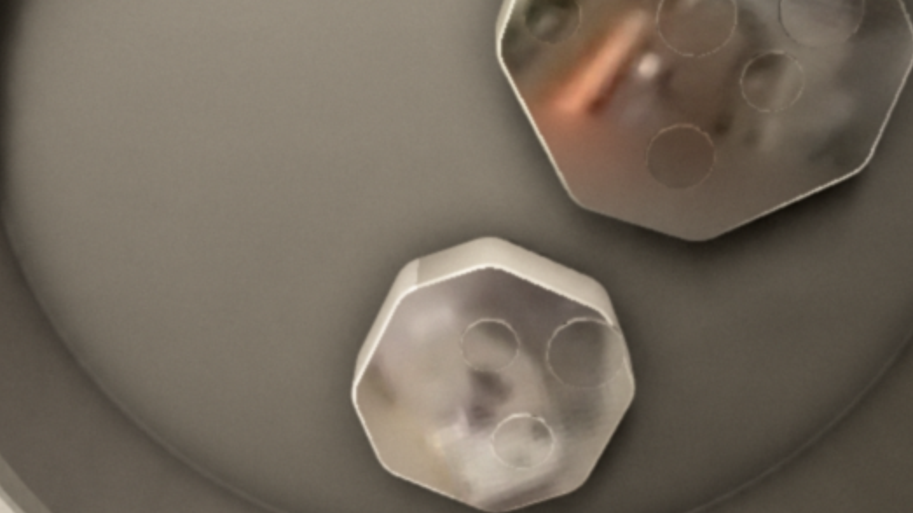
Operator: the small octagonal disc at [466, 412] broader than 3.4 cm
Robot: No.
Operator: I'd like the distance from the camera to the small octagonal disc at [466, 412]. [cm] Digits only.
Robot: 8.4
